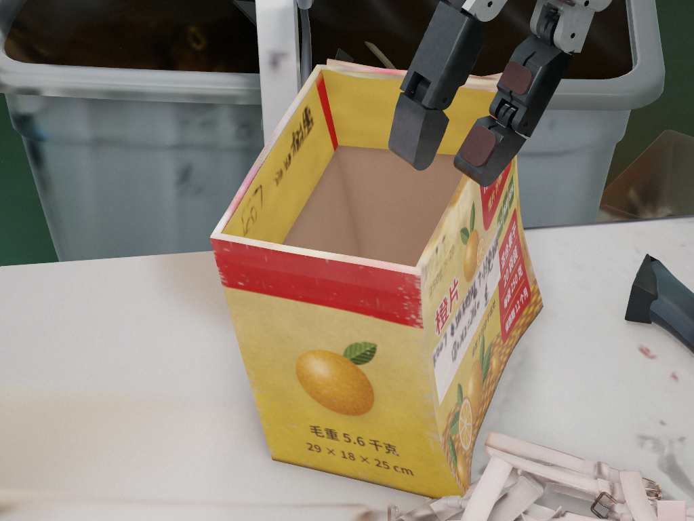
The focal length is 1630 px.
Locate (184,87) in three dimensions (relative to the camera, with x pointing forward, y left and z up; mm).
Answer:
(2317, 230, 245)

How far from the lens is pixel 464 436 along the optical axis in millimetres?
1497

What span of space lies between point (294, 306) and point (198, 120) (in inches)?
41.03

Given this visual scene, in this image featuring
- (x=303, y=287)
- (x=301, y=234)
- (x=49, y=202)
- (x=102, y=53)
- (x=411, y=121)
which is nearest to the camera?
(x=411, y=121)

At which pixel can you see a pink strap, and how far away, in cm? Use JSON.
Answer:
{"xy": [631, 496], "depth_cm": 142.5}

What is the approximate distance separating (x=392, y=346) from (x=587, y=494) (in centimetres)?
23.9

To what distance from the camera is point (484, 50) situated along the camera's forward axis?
7.761ft

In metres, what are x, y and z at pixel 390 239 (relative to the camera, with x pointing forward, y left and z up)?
(1.696, -0.045, 0.022)

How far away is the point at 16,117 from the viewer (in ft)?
7.964

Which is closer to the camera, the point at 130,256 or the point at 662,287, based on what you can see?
the point at 662,287

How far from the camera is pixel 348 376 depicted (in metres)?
1.421

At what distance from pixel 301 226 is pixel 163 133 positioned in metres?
0.894

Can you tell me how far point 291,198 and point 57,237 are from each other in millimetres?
1128

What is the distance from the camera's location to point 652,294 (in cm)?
163.1

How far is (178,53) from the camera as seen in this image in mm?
2362

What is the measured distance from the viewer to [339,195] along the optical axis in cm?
165.4

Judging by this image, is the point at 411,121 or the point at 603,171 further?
the point at 603,171

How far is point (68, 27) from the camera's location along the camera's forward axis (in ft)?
7.918
